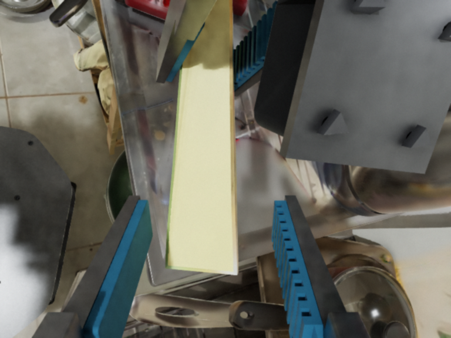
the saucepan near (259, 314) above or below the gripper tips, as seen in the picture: Below.
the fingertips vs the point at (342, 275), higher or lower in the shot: Higher.
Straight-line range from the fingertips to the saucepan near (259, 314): 32 centimeters.
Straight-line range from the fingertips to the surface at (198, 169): 2 centimeters.
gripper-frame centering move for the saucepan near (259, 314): 4 centimeters right and 27 centimeters down.
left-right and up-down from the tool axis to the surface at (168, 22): 2 centimeters left and 6 centimeters up.
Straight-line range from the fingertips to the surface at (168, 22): 7 centimeters.
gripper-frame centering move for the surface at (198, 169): 1 centimeter left and 1 centimeter up.
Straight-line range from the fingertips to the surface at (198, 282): 45 centimeters.
